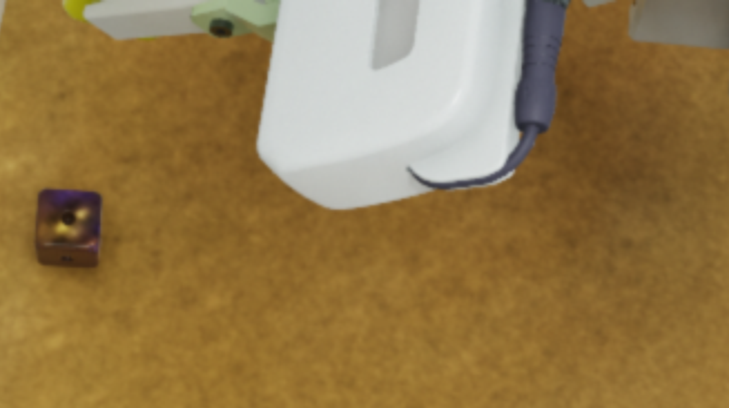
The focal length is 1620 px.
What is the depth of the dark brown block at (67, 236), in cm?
95.5
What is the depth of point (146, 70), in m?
0.990
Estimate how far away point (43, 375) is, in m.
0.937
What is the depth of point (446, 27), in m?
0.457
